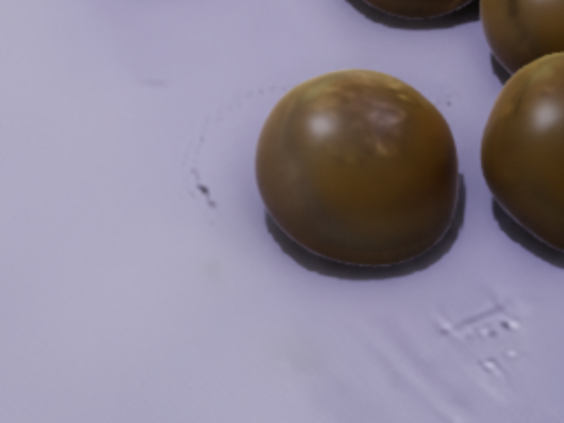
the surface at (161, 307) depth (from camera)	108.9 cm
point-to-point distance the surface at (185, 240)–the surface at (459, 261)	8.3 cm
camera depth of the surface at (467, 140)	113.3 cm
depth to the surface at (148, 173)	112.7 cm
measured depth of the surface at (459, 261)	109.8 cm
